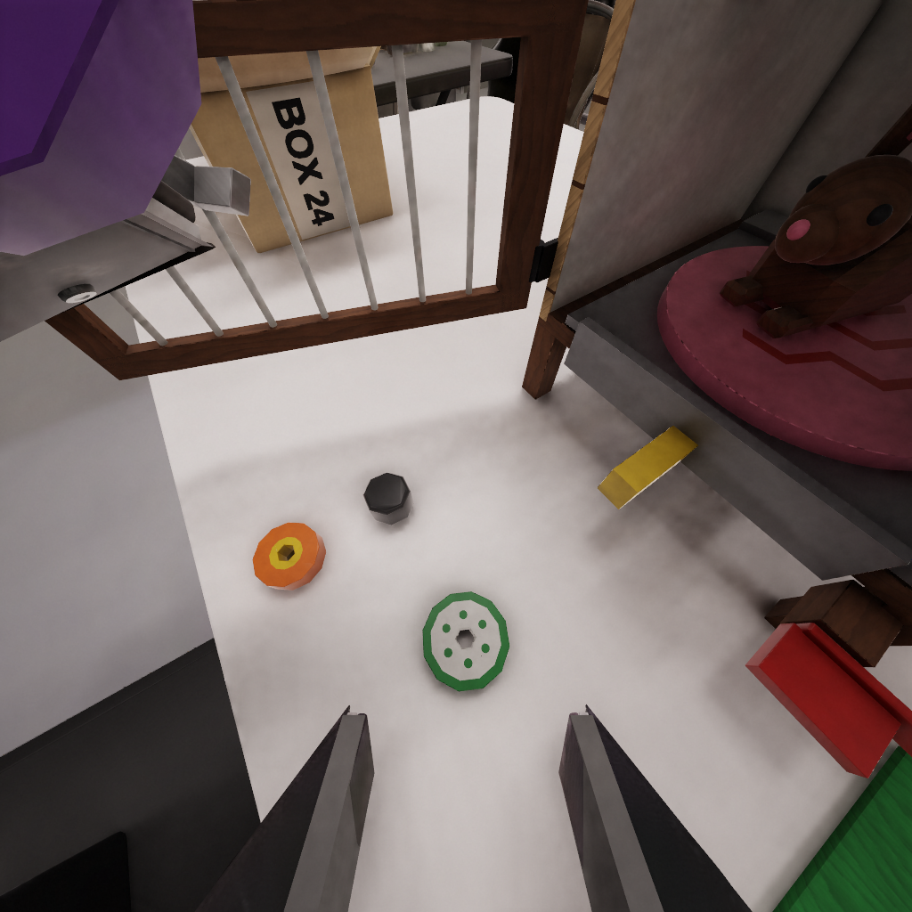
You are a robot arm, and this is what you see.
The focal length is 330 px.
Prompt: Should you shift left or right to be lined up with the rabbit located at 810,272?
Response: right

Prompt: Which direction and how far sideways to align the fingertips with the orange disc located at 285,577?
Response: left: 8.1 centimeters

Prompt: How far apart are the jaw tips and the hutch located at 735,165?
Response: 27.8 centimeters

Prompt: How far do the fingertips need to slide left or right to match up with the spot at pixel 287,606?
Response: left: 8.2 centimeters

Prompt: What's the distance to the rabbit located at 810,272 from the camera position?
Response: 12.5 centimeters

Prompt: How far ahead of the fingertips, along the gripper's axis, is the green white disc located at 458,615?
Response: 4.7 centimeters

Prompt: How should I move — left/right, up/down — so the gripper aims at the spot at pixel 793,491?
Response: right: 10.9 centimeters, up: 6.2 centimeters

